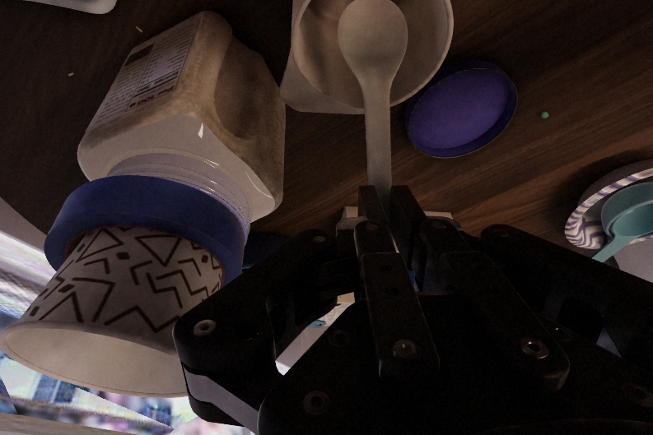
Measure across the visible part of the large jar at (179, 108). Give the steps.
Physical size ≈ 11.9 cm
Endpoints: (114, 81), (283, 151)
Size in pixels = √((283 − 114)² + (151 − 81)²) = 183 px
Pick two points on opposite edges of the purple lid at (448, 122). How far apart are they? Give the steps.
Physical size ≈ 9.5 cm
Endpoints: (419, 151), (501, 70)
Size in pixels = √((501 − 419)² + (151 − 70)²) = 115 px
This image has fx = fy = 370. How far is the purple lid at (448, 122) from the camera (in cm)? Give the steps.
Distance from the camera = focal length × physical size ÷ size in pixels = 370 × 9.5 ÷ 115 = 30.6 cm
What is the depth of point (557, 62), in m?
0.309
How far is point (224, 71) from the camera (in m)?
0.255
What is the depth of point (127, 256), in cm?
16.1
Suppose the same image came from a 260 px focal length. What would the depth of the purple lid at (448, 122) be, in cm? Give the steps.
Distance from the camera = focal length × physical size ÷ size in pixels = 260 × 9.5 ÷ 115 = 21.5 cm
